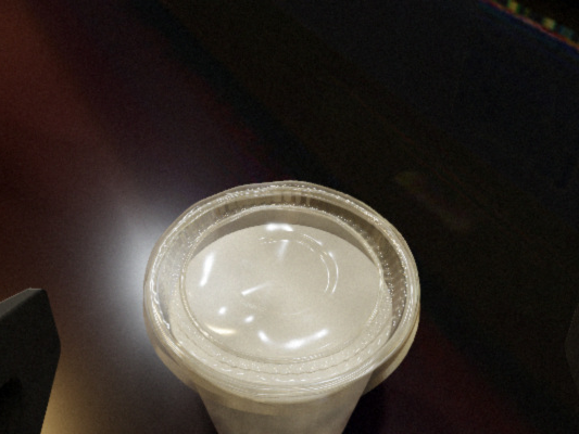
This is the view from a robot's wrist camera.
please estimate depth for the spot at pixel column 24, row 383
Roughly 9 centimeters.
Could you work out the distance between the spot at pixel column 529, row 96 and the spot at pixel column 24, row 383?
Roughly 29 centimeters.
Estimate depth: the spot at pixel column 264, row 422.
Roughly 18 centimeters.
what's the real distance the spot at pixel column 546, row 92 to the spot at pixel column 567, row 65
Roughly 2 centimeters.
closest to cam between the spot at pixel column 477, row 73 and the spot at pixel column 23, row 358?
The spot at pixel column 23, row 358.
Depth reading at the spot at pixel column 567, row 65?
Roughly 28 centimeters.
